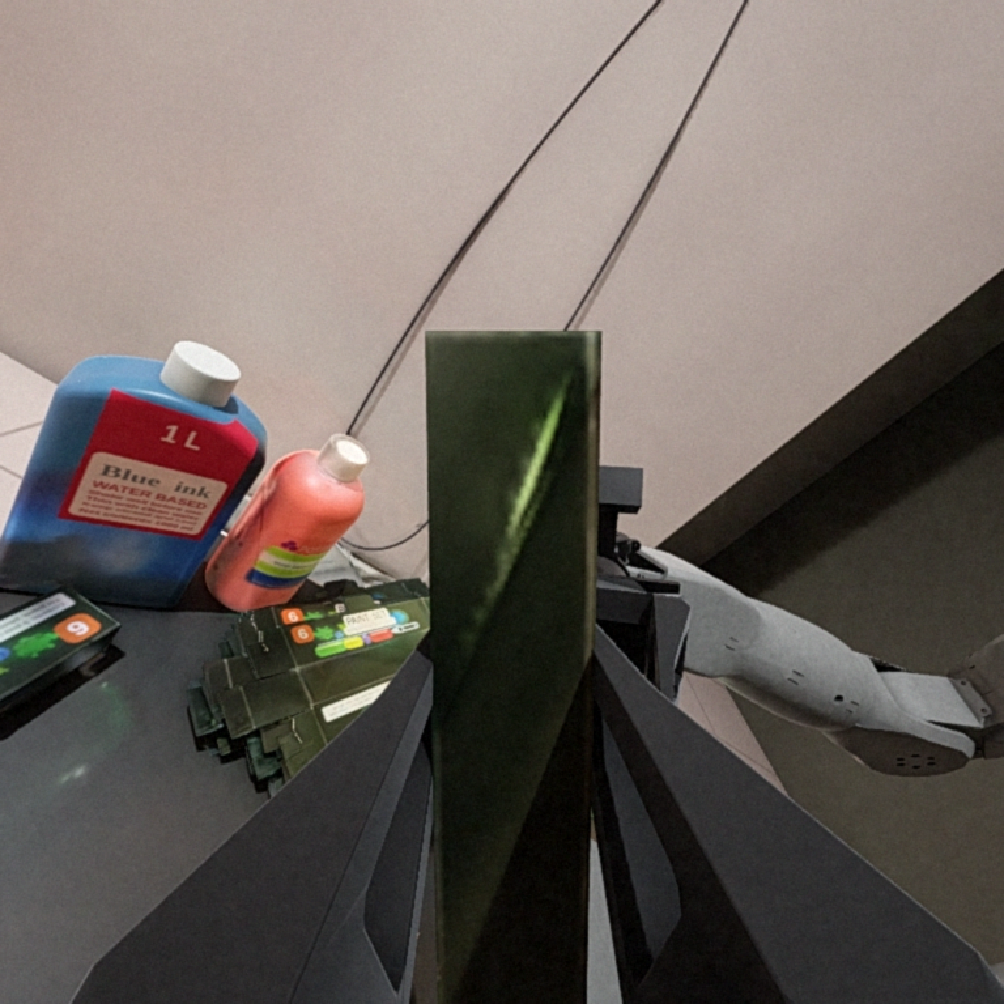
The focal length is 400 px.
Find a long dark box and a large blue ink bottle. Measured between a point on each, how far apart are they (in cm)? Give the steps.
Long dark box: pixel (523, 484), depth: about 8.1 cm
Large blue ink bottle: pixel (115, 510), depth: about 25.4 cm
Difference across the image: about 24.9 cm
Depth difference = 25.4 - 8.1 = 17.3 cm
Total distance = sqrt(difference across the image^2 + depth difference^2) = sqrt(24.9^2 + 17.3^2) = 30.3 cm
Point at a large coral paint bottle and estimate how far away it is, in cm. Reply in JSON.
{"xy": [247, 578], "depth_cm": 33.7}
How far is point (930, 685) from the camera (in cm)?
44.8
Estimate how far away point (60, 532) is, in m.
0.25
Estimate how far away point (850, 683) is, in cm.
39.3
